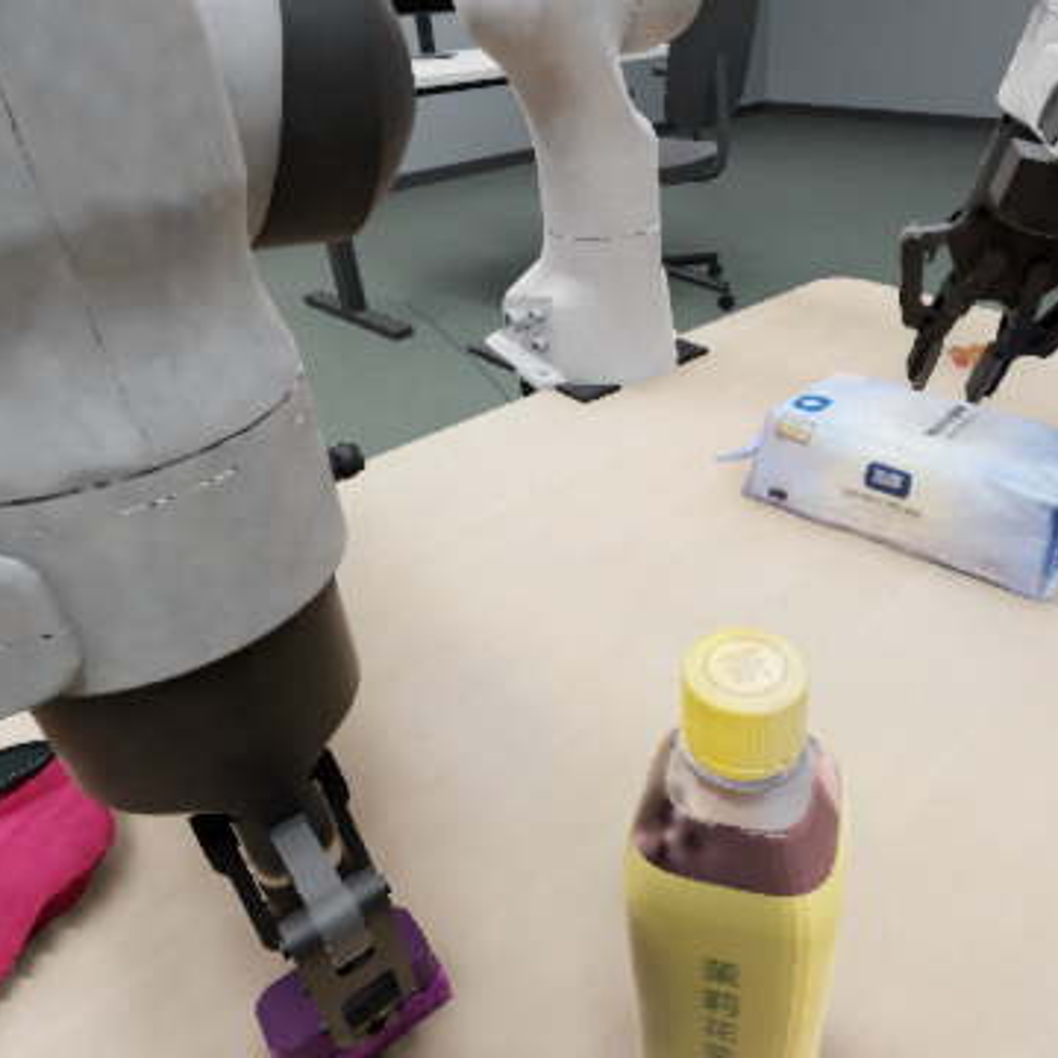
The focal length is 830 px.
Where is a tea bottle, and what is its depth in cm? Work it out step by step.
Position in the image: (756, 930)
Edge pixels: (623, 890), (843, 890)
Span in pixels = 843 - 623 = 220 px
True span ≈ 5.5 cm
Depth = focal length × true span / span in pixels = 830 × 5.5 / 220 = 20.8 cm
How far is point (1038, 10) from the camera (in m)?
0.410
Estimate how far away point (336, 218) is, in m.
0.254
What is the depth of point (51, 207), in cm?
12.7
